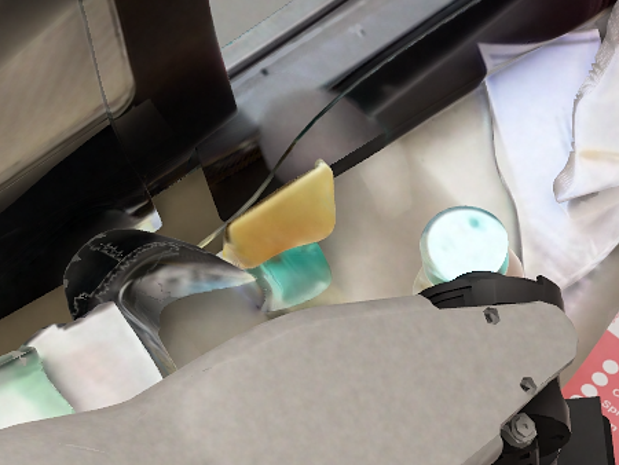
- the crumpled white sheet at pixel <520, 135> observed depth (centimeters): 151
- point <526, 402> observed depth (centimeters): 107
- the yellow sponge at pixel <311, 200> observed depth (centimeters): 146
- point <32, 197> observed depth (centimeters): 148
